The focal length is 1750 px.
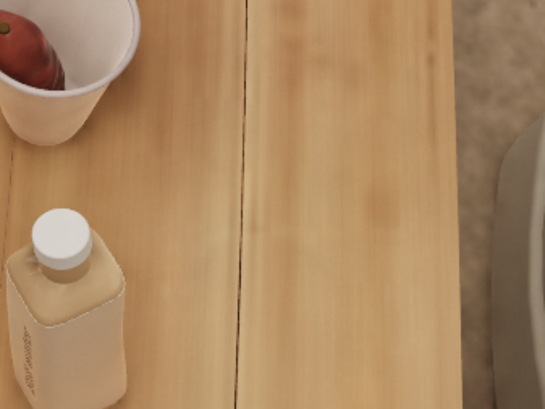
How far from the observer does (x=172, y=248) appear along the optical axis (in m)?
1.139

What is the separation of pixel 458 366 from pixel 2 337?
29.4cm

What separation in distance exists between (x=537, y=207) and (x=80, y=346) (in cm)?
65.2

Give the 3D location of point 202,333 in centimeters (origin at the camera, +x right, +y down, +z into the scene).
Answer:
(-4.4, 8.3, 111.9)

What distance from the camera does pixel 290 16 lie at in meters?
1.226

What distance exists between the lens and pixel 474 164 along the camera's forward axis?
5.651ft

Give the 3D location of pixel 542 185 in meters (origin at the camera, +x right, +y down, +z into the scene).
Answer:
(0.237, -0.017, 1.537)

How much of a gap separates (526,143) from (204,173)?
0.522 m

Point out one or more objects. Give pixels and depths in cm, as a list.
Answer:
- cup [68,12]: 111.6 cm
- water bottle [60,390]: 101.9 cm

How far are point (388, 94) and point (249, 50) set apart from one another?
10.1cm

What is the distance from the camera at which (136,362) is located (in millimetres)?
1103

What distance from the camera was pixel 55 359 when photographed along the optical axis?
978 mm

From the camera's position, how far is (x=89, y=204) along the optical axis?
3.747 feet

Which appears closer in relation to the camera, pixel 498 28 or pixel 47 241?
pixel 47 241

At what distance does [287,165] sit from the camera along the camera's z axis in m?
1.178

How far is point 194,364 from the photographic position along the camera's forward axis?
1.109 metres

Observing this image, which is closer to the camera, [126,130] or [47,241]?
[47,241]
